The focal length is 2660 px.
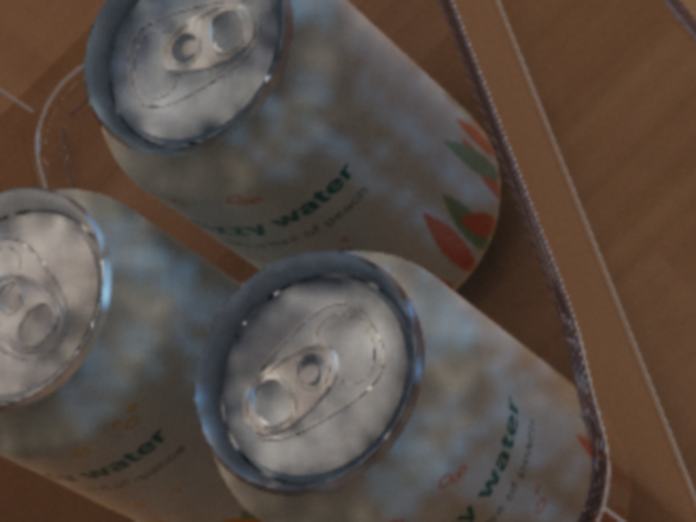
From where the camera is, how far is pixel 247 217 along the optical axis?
2.057 ft

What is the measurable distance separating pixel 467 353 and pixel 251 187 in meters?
0.073

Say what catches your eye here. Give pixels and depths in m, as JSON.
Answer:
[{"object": "white soda can", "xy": [221, 111], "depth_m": 0.608}]

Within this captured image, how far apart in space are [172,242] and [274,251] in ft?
0.089

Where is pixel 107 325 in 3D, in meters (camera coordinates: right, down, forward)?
(-0.055, 0.015, 0.604)

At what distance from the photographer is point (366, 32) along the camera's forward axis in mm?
632

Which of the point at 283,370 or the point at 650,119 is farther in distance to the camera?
the point at 650,119

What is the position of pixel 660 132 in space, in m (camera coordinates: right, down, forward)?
(0.082, -0.034, 0.697)

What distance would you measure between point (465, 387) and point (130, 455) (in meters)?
0.097

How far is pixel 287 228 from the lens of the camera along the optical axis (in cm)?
63.5

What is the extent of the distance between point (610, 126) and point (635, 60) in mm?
19

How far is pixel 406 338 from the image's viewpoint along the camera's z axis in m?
0.569

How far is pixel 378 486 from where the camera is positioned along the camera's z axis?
1.853ft

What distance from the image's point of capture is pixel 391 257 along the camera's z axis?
1.929 ft

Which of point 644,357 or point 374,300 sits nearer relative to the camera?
point 374,300

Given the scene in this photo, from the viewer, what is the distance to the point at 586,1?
2.362 ft

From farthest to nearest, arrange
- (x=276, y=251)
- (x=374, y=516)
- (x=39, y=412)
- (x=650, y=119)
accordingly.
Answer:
(x=650, y=119) > (x=276, y=251) > (x=39, y=412) > (x=374, y=516)

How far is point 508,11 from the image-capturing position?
2.394 ft
